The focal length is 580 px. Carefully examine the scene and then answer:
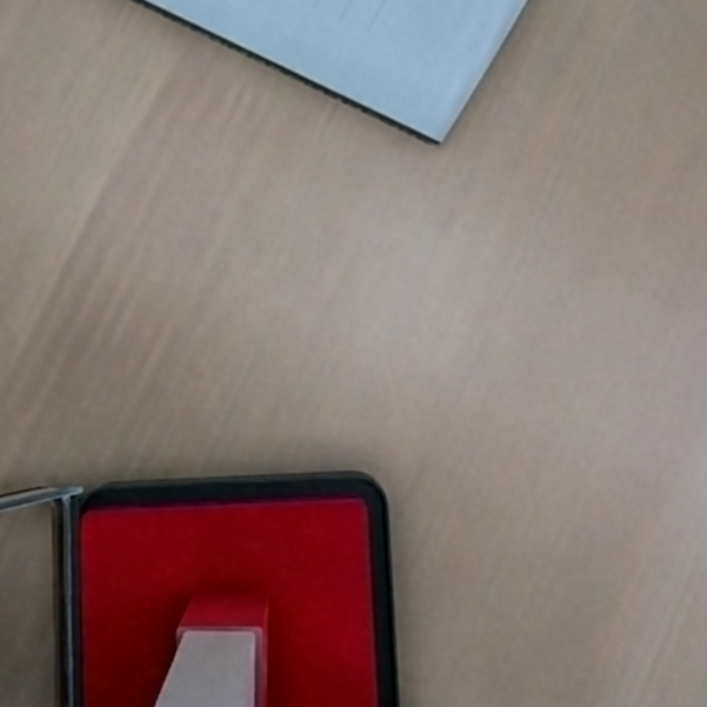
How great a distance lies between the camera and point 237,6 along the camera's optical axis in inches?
6.08

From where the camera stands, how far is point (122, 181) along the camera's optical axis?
0.152 meters

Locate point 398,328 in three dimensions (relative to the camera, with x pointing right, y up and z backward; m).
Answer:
(0.011, 0.007, -0.157)

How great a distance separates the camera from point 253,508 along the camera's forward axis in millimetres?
142

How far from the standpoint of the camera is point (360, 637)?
0.143 meters

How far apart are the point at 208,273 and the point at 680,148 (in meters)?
0.134

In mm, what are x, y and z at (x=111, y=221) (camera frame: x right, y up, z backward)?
(-67, 36, -151)

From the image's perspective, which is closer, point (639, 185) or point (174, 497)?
point (174, 497)

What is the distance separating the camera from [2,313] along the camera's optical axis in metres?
0.146

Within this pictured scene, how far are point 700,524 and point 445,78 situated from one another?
0.136 metres

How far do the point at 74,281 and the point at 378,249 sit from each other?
83mm

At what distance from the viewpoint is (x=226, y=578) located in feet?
0.460

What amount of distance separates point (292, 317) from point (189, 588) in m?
0.073

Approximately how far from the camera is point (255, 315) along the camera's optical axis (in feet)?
0.503

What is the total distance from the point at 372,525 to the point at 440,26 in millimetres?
135

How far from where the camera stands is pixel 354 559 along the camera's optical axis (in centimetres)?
14.4

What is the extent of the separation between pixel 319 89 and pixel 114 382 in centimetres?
9.8

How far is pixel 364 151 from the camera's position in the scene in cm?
15.9

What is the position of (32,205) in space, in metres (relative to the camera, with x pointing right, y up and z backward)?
(-0.089, 0.041, -0.149)
